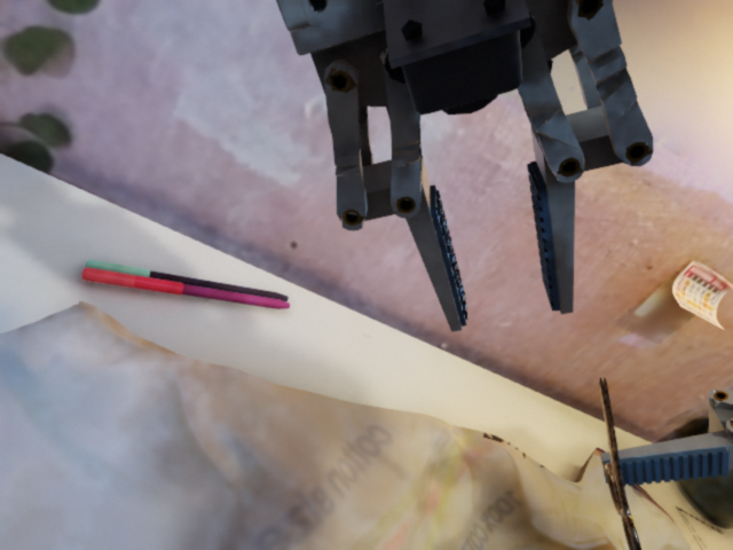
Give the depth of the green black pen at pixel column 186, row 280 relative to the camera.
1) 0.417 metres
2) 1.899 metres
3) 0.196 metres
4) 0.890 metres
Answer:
1
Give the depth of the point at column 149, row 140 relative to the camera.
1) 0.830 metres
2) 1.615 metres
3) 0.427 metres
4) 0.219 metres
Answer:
3
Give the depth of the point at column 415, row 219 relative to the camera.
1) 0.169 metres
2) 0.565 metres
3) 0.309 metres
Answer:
1
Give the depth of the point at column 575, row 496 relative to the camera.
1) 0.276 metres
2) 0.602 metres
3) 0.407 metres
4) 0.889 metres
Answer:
3
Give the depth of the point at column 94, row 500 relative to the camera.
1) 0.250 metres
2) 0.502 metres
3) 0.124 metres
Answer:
1
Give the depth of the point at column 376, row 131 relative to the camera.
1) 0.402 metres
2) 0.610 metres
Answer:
1
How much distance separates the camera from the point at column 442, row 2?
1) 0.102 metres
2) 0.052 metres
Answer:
1
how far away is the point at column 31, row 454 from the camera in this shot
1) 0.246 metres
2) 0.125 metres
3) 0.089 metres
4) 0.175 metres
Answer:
1
